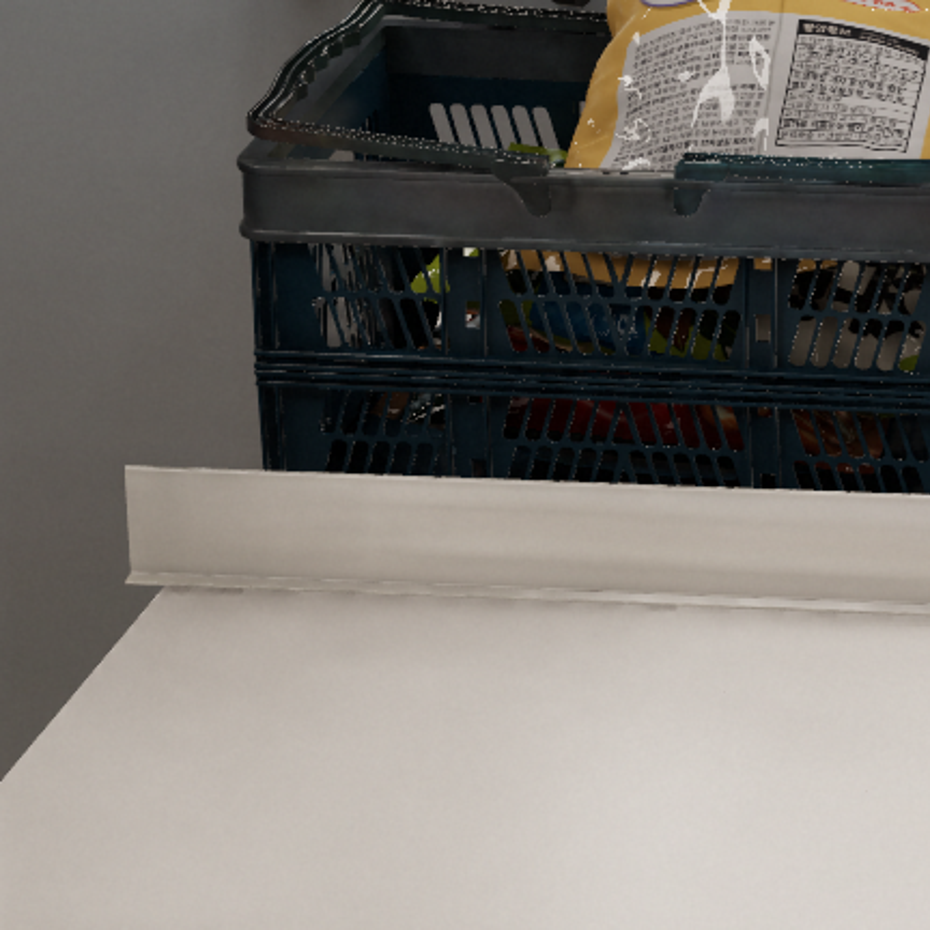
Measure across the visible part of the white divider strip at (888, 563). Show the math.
Actual size ~ 4.7 cm
Endpoints: (886, 613), (891, 492)
Apparent size = sqrt((891 - 886)**2 + (613 - 492)**2) = 121 px
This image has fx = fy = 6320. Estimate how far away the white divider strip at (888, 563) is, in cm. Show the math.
Distance = focal length * actual size / apparent size = 6320 * 4.7 / 121 = 245.5 cm
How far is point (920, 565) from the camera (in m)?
2.41
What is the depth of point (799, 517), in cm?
241.0
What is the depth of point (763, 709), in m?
2.32
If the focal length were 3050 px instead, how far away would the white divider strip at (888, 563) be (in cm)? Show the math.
Distance = focal length * actual size / apparent size = 3050 * 4.7 / 121 = 118.5 cm
